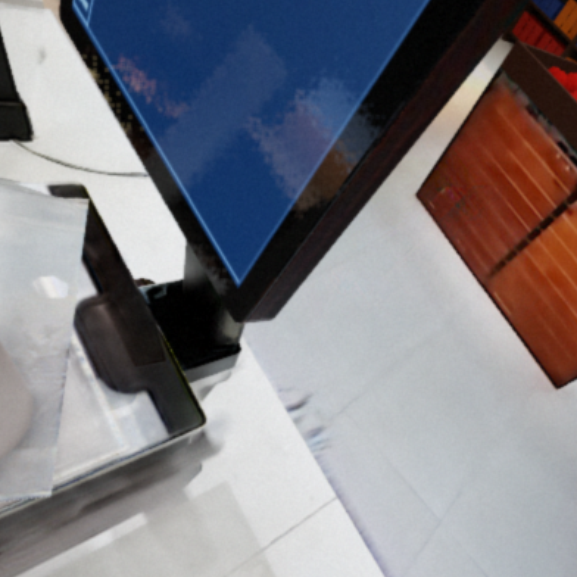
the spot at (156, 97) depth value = 334 millimeters
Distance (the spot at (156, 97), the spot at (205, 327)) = 301 millimeters
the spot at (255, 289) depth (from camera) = 263 millimeters
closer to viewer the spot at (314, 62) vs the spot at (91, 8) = the spot at (314, 62)
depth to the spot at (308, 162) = 227 millimeters
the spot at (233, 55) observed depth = 269 millimeters
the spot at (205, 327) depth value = 564 millimeters
